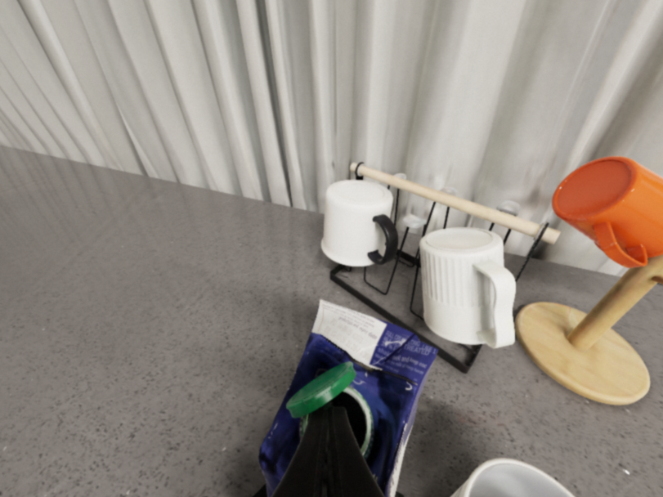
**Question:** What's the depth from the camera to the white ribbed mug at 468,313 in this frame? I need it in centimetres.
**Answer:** 25.3 centimetres.

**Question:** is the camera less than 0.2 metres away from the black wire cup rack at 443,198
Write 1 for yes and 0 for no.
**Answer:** 0

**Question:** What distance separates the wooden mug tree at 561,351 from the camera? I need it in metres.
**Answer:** 0.331 metres.

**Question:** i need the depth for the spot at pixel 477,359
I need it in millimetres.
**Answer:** 337 millimetres.

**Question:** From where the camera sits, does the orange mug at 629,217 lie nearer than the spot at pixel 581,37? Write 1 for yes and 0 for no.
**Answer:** 1

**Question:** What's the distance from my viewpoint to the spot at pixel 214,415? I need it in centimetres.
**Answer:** 28.8 centimetres.

